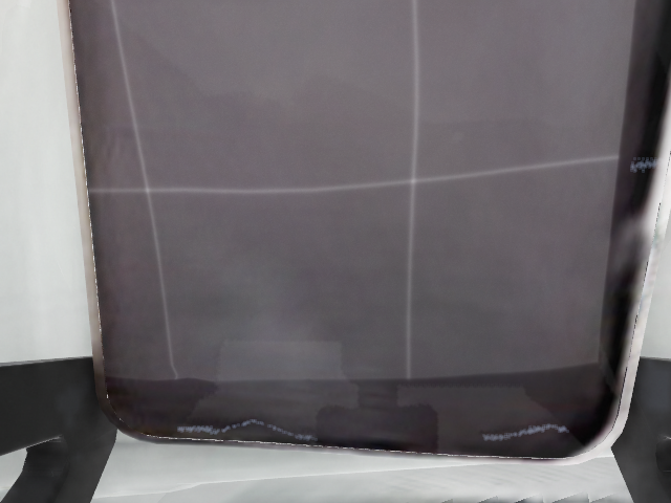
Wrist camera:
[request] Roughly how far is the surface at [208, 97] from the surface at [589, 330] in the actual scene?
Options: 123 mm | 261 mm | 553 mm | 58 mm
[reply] 58 mm
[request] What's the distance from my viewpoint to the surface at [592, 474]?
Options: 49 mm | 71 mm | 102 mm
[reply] 102 mm
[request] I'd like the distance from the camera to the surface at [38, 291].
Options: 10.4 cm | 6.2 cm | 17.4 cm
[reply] 10.4 cm
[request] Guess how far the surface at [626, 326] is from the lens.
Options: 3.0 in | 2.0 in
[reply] 3.0 in
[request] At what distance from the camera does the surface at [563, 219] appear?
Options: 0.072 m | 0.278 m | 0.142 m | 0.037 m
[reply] 0.072 m
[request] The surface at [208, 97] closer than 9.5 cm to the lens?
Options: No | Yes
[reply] Yes
